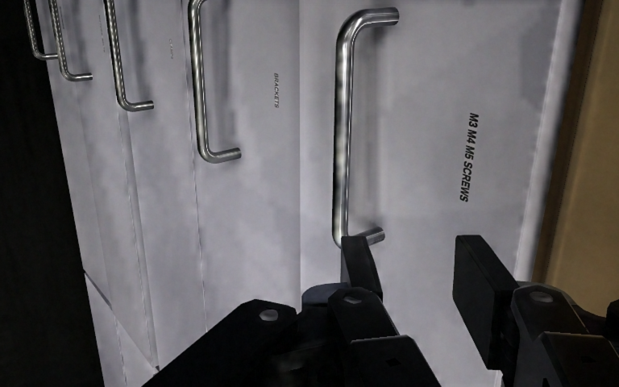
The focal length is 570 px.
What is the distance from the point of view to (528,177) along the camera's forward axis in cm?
19.9

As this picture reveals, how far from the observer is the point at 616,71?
0.170m

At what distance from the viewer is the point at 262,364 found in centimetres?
11.5

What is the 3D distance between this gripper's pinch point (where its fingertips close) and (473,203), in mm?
65

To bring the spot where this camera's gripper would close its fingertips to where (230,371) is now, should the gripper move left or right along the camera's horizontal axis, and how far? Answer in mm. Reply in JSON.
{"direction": "left", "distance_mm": 44}

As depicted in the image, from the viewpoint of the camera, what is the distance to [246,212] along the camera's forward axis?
0.386 metres

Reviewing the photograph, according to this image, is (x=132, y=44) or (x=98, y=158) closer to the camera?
(x=132, y=44)

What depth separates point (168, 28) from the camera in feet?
1.371

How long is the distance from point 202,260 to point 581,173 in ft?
1.115

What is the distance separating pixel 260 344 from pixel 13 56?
840 millimetres

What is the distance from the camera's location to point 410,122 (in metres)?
0.238

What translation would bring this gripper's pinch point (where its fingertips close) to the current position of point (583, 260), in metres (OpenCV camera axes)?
(0.064, 0.001, 0.024)

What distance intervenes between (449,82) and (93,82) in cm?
45.8

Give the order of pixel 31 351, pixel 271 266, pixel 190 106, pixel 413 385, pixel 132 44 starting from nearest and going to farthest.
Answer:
pixel 413 385 < pixel 271 266 < pixel 190 106 < pixel 132 44 < pixel 31 351

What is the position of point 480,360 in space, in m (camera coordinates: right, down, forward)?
(0.072, 0.071, 0.239)

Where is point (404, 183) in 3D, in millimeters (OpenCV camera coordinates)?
(42, -4, 250)

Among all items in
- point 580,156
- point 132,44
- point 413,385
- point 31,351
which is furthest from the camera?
point 31,351

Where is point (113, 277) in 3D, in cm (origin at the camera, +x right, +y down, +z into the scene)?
(-24.7, 10.6, 71.1)

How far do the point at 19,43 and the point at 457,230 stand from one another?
2.551 feet

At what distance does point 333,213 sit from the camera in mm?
249

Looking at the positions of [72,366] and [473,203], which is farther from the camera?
[72,366]

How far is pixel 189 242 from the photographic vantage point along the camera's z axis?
1.600 feet

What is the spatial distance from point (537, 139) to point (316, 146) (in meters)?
0.128

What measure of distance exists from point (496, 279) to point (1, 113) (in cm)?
85.2

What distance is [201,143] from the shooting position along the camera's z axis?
0.352 meters

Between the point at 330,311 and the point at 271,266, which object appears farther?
the point at 271,266

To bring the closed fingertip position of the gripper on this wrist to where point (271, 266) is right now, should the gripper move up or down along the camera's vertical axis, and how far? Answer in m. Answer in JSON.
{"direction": "down", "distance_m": 0.027}
